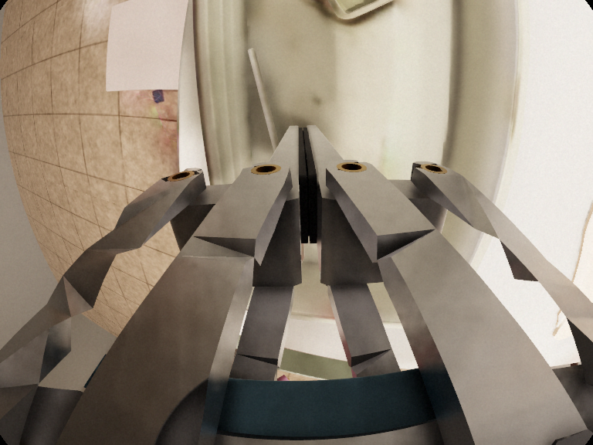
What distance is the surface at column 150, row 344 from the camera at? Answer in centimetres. 1.5 centimetres.
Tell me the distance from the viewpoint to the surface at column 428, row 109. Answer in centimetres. 10.8 centimetres.
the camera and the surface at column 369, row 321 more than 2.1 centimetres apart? Yes.
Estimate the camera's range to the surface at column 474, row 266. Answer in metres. 0.101 metres.
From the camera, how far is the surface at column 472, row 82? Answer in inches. 3.4 inches.
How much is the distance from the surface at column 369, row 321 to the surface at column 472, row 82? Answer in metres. 0.118 metres.
